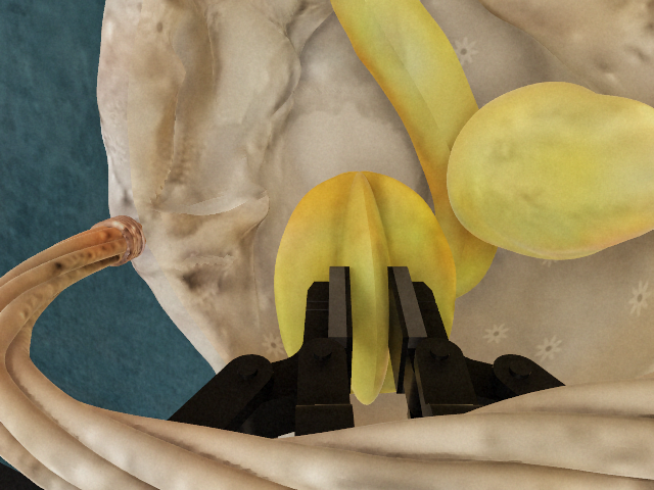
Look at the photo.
Operator: Depth estimate for the spot at pixel [555, 226], please. Give it in centimetres. Leave out the unit.
Robot: 14.0
Operator: Depth estimate for the yellow fruit at [519, 147], please. Give it in centimetres. Leave out the unit.
Robot: 14.4
Operator: Depth estimate for the spot at pixel [415, 369], please. Give it in centimetres. Leave out the unit.
Robot: 11.9
Operator: Depth estimate for the spot at pixel [432, 28], please. Give it in centimetres. Leave out the unit.
Robot: 18.4
Operator: Depth estimate for the spot at pixel [295, 62], please. Give it in centimetres. Leave out the unit.
Robot: 22.4
